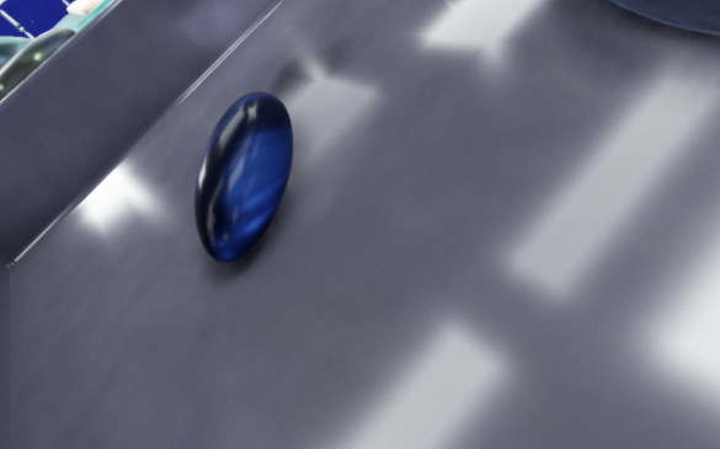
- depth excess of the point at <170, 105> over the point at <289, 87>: 4.6 cm
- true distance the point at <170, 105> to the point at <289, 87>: 8.9 cm
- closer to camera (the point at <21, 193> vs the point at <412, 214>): the point at <412, 214>
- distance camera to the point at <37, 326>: 13.5 cm
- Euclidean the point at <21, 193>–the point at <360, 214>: 18.2 cm
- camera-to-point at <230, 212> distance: 9.8 cm
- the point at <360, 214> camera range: 9.7 cm
